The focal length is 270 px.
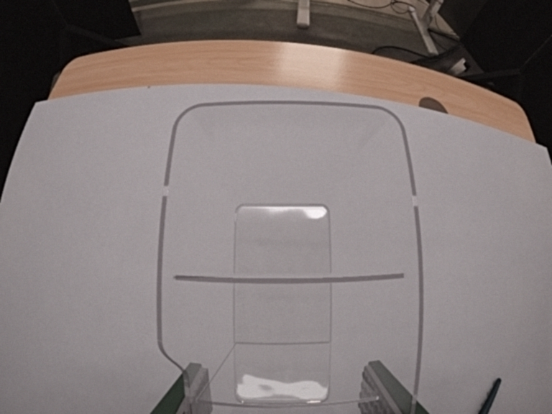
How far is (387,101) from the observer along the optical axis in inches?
10.47

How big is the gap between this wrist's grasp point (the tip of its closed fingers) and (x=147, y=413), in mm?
181

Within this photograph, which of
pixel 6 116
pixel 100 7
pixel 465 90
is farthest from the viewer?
pixel 100 7

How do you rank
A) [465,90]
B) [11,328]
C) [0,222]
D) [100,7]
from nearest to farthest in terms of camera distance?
[11,328] → [0,222] → [465,90] → [100,7]

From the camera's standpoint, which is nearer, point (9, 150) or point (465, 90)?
point (465, 90)

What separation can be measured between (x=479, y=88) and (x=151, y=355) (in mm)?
553

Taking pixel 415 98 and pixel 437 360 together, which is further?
pixel 415 98

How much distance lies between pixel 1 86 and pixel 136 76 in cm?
111.6

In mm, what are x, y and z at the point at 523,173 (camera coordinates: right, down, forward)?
(344, -46, 257)

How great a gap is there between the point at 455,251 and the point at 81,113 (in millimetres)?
438

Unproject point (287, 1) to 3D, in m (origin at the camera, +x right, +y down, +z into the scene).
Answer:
(0.067, -1.167, 1.205)

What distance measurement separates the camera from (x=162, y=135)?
241mm

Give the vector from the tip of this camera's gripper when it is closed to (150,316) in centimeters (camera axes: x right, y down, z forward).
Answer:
(-10.9, 2.0, 10.5)

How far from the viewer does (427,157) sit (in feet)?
0.818

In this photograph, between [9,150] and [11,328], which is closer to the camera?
[11,328]

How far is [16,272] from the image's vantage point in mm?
192

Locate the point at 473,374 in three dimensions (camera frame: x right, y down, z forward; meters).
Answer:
(0.207, 0.175, 0.188)

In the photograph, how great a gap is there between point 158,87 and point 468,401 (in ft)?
1.589

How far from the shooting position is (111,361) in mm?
180

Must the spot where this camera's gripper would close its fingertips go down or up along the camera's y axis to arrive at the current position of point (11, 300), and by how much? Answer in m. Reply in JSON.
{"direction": "down", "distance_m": 0.032}

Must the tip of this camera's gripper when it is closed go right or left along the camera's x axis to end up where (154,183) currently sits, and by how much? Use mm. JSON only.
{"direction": "left", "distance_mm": 115}

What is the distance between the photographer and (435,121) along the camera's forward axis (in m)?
0.264

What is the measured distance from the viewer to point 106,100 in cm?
25.1

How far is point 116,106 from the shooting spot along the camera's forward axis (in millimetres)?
249

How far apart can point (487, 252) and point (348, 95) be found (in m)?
0.231

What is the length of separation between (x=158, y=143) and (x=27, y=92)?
1300mm

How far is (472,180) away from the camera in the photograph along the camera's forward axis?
24.6 cm
